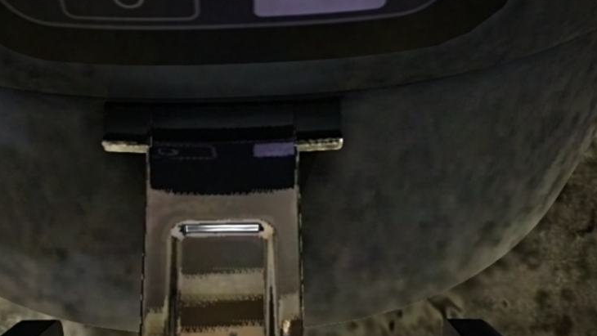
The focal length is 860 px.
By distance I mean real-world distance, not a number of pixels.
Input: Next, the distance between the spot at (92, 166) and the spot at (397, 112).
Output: Approx. 6.9 centimeters.
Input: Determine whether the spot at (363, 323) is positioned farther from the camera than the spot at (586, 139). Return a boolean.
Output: True
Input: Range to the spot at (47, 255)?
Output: Approx. 23.5 centimeters.
